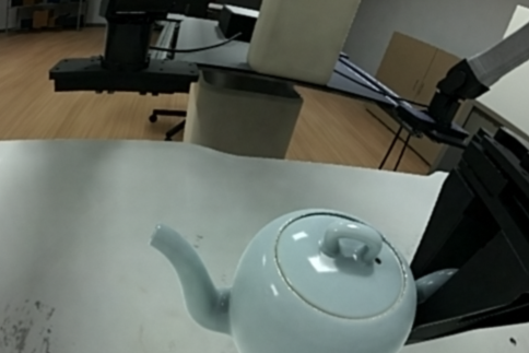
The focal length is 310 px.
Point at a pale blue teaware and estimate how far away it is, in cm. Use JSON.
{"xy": [342, 269], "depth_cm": 9.3}
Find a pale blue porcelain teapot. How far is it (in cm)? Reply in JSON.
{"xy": [251, 308], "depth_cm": 9.0}
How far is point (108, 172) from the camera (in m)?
0.245
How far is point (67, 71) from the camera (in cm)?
25.1
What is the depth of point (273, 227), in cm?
10.6
